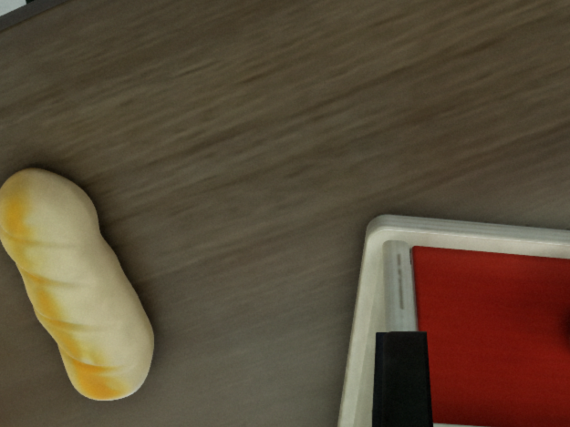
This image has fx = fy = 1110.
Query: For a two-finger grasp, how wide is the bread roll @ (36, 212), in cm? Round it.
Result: Close to 3 centimeters.
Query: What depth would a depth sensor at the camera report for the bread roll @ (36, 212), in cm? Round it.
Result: I'd say 36 centimeters.
